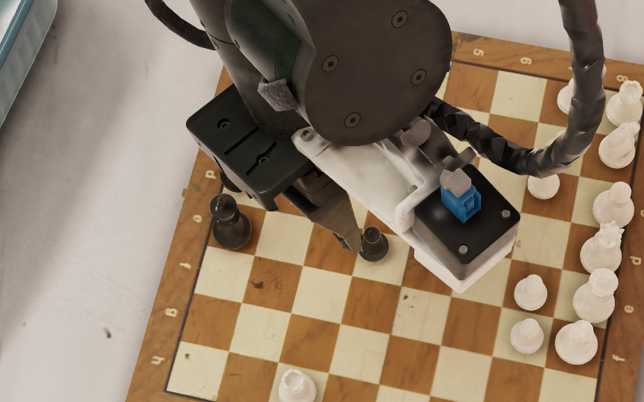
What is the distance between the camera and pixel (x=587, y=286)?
62.0 cm

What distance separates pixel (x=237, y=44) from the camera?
45.8 cm

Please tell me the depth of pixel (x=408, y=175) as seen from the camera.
51.1 cm

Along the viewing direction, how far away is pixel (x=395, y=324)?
64.5 cm

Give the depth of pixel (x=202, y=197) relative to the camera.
67.5 cm

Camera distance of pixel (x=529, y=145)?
67.4 cm

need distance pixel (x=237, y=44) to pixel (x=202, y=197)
22.6 cm

